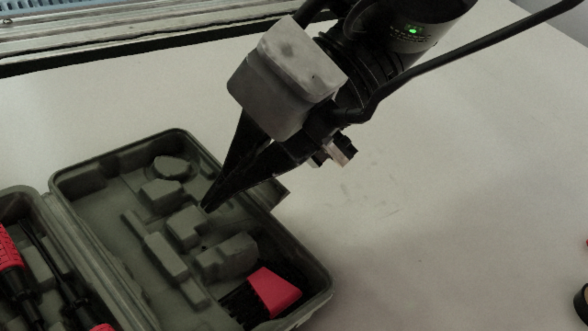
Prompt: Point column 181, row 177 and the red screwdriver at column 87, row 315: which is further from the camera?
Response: Point column 181, row 177.

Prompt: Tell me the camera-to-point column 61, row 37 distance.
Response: 54.8 cm.

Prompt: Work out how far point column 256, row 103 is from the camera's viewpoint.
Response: 24.5 cm.

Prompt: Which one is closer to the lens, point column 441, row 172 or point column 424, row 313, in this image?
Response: Point column 424, row 313.

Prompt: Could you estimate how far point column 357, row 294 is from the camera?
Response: 38.0 cm.

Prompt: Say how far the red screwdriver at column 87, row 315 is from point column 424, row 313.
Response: 23.1 cm.

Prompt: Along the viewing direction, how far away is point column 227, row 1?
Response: 67.2 cm.

